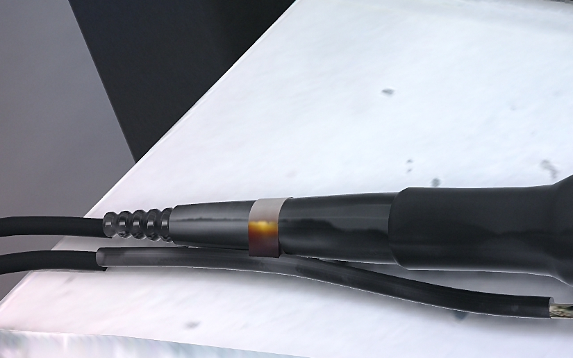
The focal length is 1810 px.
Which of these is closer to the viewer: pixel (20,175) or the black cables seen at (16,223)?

Closer: the black cables seen at (16,223)

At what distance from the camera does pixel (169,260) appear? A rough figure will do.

It's roughly 0.40 m from the lens.

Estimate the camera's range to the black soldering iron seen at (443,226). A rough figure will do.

Roughly 0.36 m.

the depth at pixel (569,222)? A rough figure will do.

The camera is 0.35 m from pixel (569,222).

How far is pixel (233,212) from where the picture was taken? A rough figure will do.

Roughly 0.39 m.

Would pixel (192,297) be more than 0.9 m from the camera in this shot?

No

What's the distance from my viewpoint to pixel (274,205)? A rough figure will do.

Around 0.39 m.

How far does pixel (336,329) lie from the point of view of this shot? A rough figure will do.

I'd say 0.37 m.

